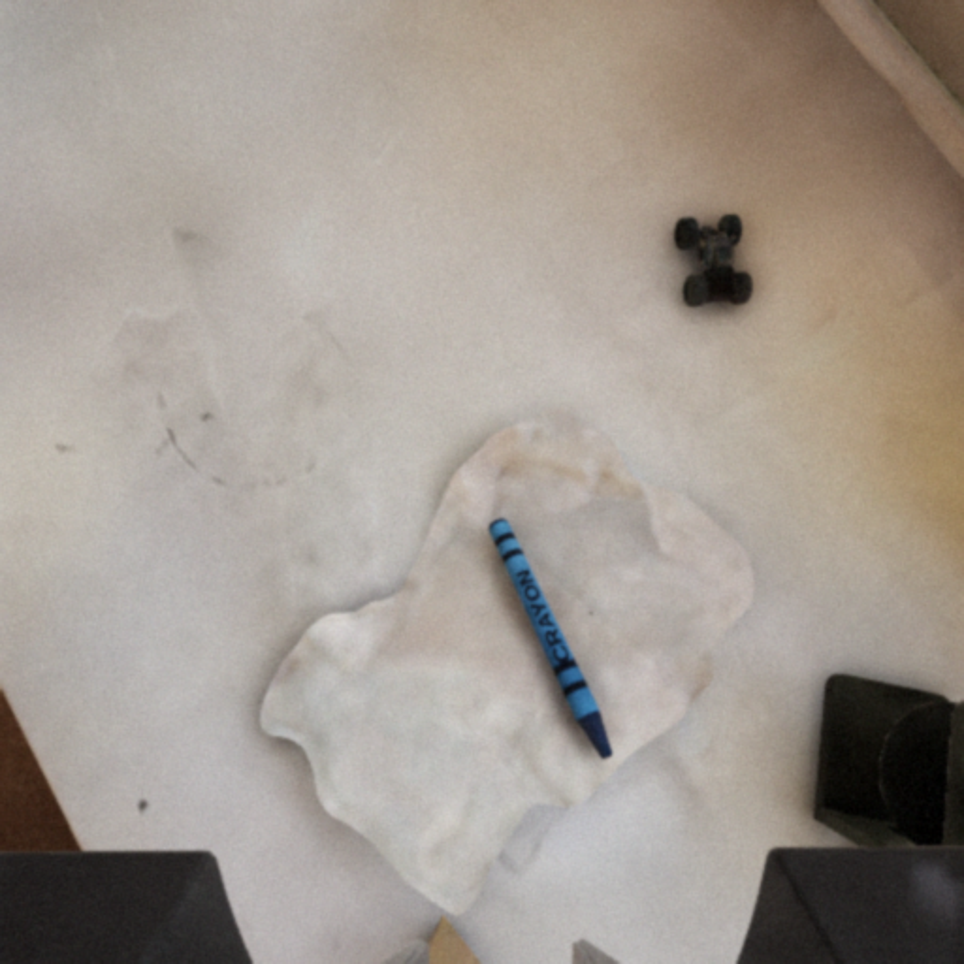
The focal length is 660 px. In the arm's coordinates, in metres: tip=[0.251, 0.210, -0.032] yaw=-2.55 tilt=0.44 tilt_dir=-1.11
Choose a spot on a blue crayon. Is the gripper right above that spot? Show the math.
Blue crayon: at (548, 642)
Where the gripper would land: (486, 844)
Error right in the image ≈ 0.020 m
Error up in the image ≈ 0.059 m
Image right, in the arm's axes = (cos(yaw), sin(yaw)) = (cos(-2.55), sin(-2.55)) = (-0.830, -0.558)
Image up, in the arm's axes = (-sin(yaw), cos(yaw)) = (0.558, -0.830)
Move = error right × image right + error up × image up = 0.020 × (-0.830, -0.558) + 0.059 × (0.558, -0.830) = (0.016, -0.060) m
Goal = tip + move = (0.251, 0.210) + (0.016, -0.060) = (0.267, 0.150) m
Distance to move = √(0.016² + (-0.060)²) = 0.062 m
Lined up (within 0.02 m)? 0.062 ≥ 0.02, so no
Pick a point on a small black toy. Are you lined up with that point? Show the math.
Small black toy: at (725, 232)
Where the gripper would land: (486, 844)
Error right in the image ≈ 0.104 m
Error up in the image ≈ 0.221 m
Image right, in the arm's axes = (cos(yaw), sin(yaw)) = (cos(-2.55), sin(-2.55)) = (-0.830, -0.558)
Image up, in the arm's axes = (-sin(yaw), cos(yaw)) = (0.558, -0.830)
Move = error right × image right + error up × image up = 0.104 × (-0.830, -0.558) + 0.221 × (0.558, -0.830) = (0.037, -0.241) m
Goal = tip + move = (0.251, 0.210) + (0.037, -0.241) = (0.288, -0.031) m
Distance to move = √(0.037² + (-0.241)²) = 0.244 m
Lined up (within 0.02 m)? 0.244 ≥ 0.02, so no
